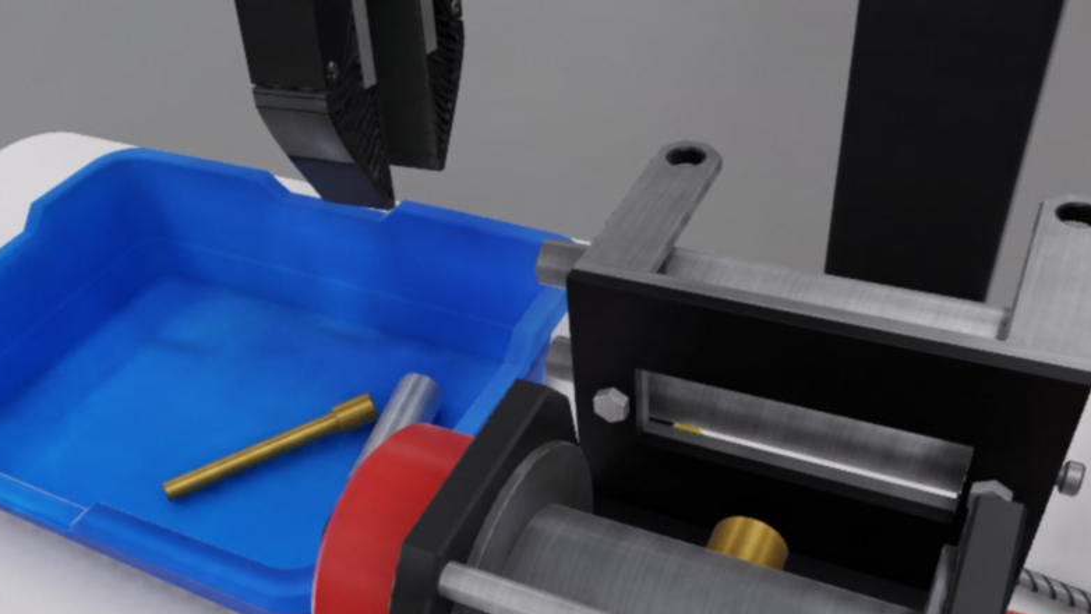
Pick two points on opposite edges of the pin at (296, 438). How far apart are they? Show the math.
True span: about 10.9 cm
Endpoints: (166, 494), (373, 405)
Span in the image = sqrt((373 - 166)^2 + (494 - 405)^2) = 225 px
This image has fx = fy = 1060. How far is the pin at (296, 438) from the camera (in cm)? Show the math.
Distance from the camera = focal length * true span / span in the image = 1060 * 10.9 / 225 = 51.4 cm
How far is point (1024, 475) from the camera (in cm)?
26.8
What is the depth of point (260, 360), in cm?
59.0
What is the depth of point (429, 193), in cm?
212.2
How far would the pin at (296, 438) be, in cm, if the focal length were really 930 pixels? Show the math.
Distance from the camera = focal length * true span / span in the image = 930 * 10.9 / 225 = 45.1 cm
